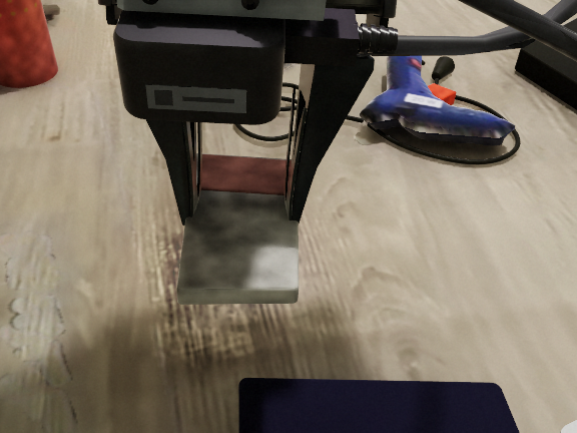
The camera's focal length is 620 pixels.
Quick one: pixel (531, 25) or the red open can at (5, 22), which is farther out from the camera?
The red open can at (5, 22).
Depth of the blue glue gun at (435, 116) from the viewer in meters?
~0.485 metres.
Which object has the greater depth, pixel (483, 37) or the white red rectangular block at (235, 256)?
The white red rectangular block at (235, 256).
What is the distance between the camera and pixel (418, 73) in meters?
~0.544 metres.
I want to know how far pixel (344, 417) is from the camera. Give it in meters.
~0.271 metres.
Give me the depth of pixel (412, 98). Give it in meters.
~0.504 metres.
